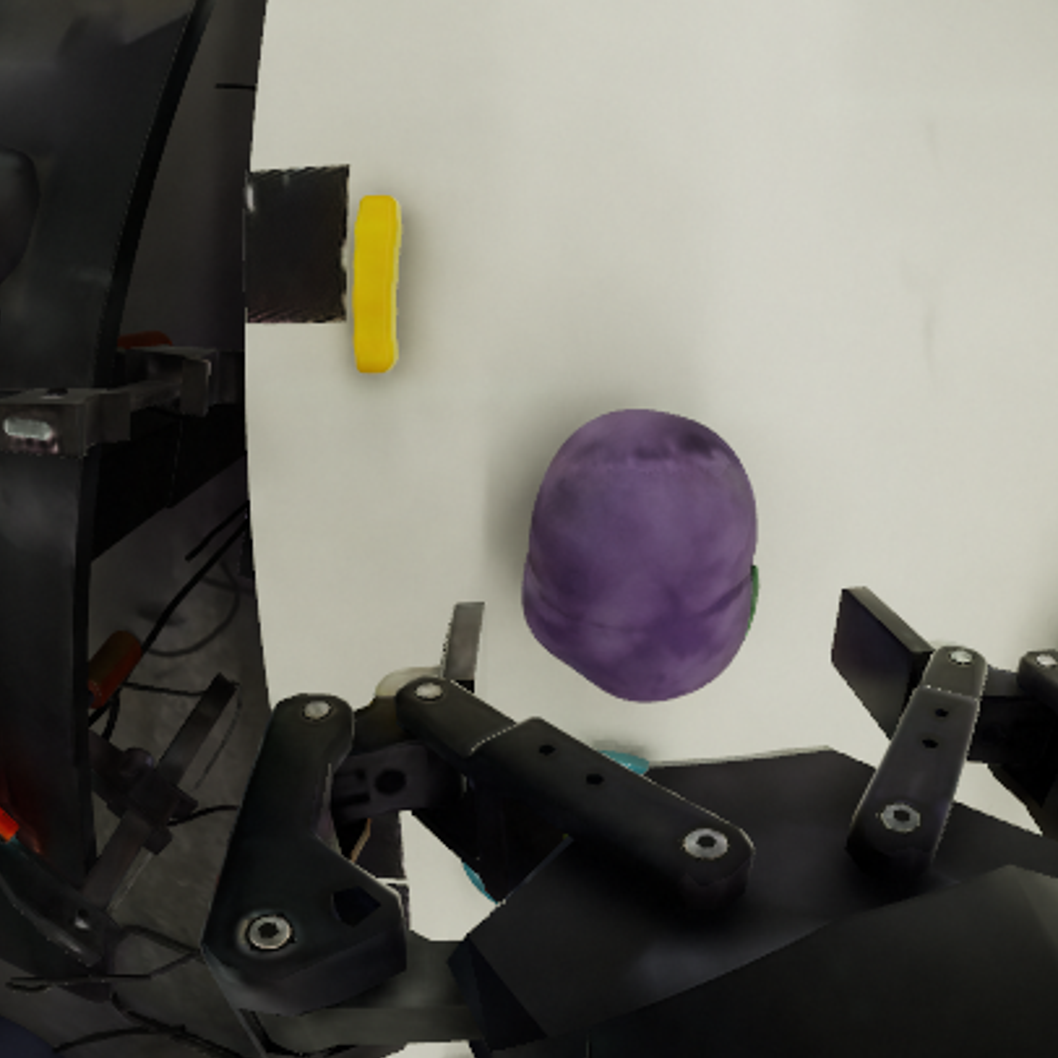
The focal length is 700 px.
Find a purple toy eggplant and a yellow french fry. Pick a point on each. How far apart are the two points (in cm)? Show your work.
Purple toy eggplant: at (650, 501), depth ≈ 16.5 cm
Yellow french fry: at (381, 332), depth ≈ 20.0 cm
Offset across the image ≈ 8.8 cm
Depth offset = 20.0 − 16.5 = 3.5 cm
Straight-line distance = √(offset across the image² + depth offset²) = √(8.8² + 3.5²) = 9.5 cm
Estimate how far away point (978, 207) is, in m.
0.20
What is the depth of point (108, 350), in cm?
21.4
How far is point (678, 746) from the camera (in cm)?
25.9
